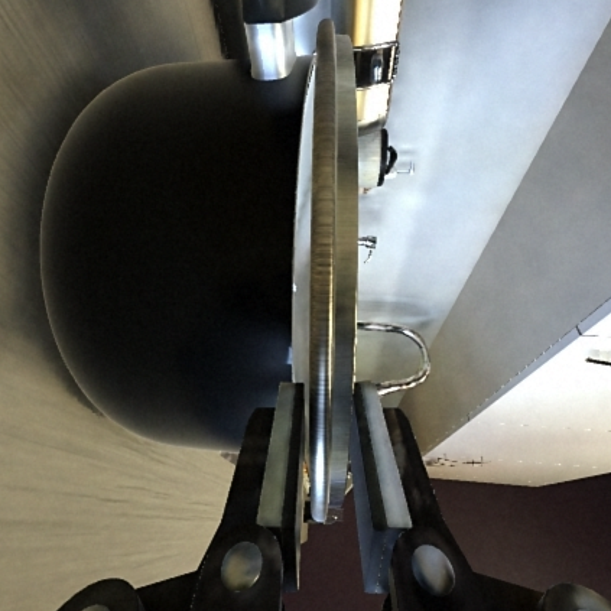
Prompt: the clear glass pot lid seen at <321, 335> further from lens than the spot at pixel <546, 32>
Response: no

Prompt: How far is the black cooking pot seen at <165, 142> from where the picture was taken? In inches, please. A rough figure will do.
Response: 4 inches

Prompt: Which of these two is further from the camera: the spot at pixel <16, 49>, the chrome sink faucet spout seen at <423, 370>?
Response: the chrome sink faucet spout seen at <423, 370>

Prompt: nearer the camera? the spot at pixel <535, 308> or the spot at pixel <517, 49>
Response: the spot at pixel <517, 49>

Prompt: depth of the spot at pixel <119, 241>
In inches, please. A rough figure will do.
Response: 4 inches

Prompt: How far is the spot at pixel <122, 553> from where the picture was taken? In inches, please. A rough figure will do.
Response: 7 inches

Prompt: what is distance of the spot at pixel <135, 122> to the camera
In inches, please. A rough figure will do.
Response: 4 inches

